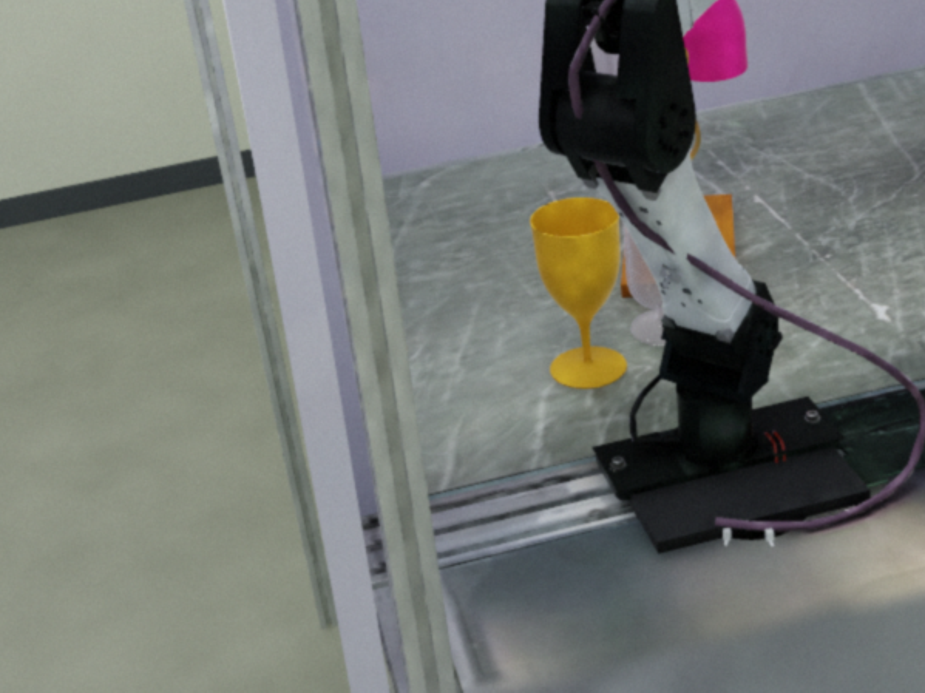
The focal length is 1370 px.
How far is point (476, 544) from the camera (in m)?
1.128
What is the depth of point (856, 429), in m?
1.198
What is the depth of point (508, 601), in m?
1.055
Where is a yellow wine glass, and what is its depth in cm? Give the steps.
Position in the image: (589, 270)
Endpoints: (573, 197), (583, 388)
Size in pixels = √((583 - 573)² + (388 - 197)²) = 191 px
Actual size ≈ 18.4 cm
Distance from the camera = focal length × actual size / size in pixels = 1370 × 18.4 / 191 = 132.0 cm
